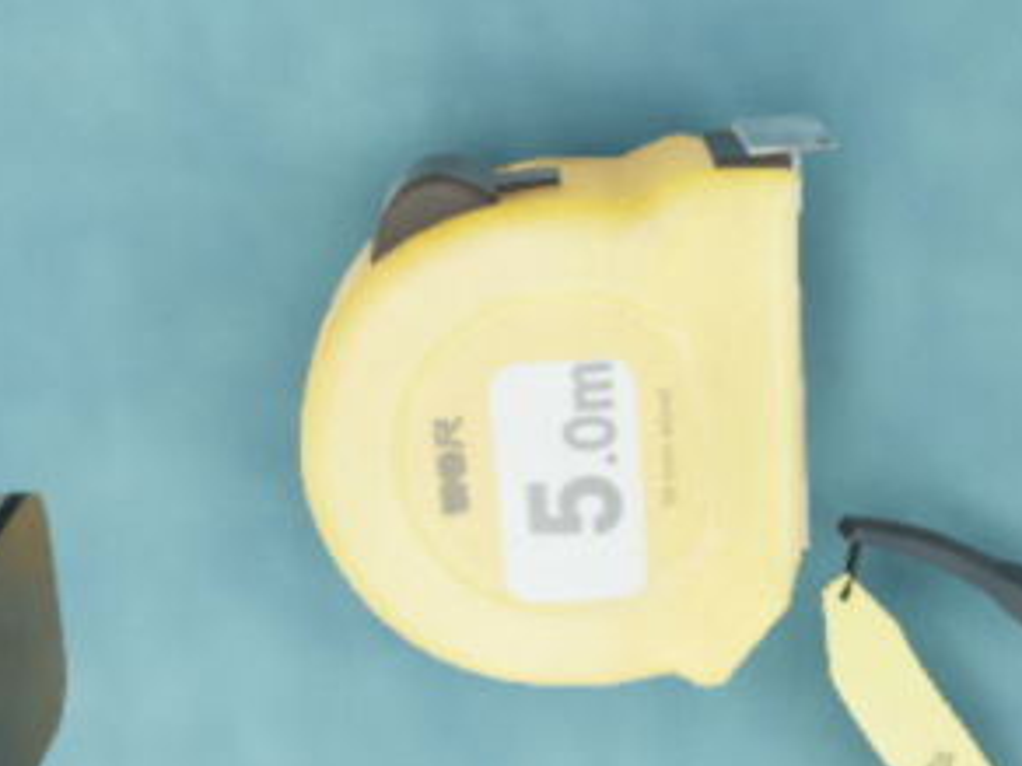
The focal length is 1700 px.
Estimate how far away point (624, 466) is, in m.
0.200
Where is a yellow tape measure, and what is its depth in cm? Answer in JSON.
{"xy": [474, 400], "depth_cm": 19.9}
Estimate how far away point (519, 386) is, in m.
0.198
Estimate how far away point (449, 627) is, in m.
0.206
